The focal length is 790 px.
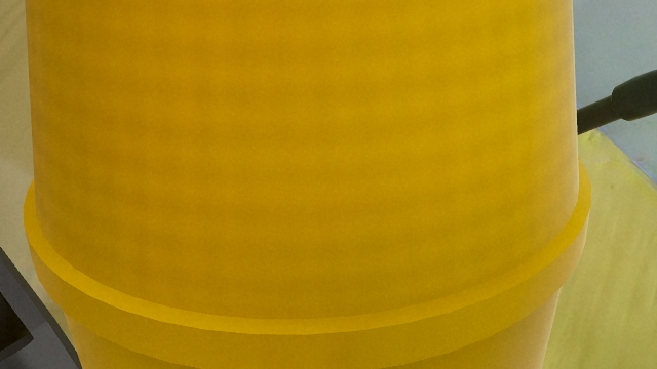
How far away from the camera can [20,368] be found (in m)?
0.24

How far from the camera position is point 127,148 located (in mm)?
47

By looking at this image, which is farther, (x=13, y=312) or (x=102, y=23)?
(x=13, y=312)

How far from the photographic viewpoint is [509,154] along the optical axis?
1.95 inches

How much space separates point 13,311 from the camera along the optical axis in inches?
9.73

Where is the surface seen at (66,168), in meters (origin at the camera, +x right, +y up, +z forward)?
(-0.017, 0.001, 0.052)

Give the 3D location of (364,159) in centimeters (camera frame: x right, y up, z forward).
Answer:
(0.2, 0.1, 4.5)

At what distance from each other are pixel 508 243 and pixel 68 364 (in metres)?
0.22

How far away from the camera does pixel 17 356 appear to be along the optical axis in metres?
0.24

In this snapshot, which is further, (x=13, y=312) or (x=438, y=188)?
(x=13, y=312)

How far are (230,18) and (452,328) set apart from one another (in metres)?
0.02

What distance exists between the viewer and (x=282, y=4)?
0.04 metres

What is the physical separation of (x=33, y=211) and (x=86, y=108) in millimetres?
17

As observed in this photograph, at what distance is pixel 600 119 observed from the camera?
1.587 ft

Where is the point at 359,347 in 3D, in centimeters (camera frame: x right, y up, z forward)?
(0.2, -1.0, 4.8)

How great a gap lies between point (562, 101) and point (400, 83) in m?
0.01

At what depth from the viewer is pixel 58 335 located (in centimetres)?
24.8

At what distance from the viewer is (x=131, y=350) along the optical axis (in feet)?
0.17

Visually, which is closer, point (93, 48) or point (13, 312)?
point (93, 48)
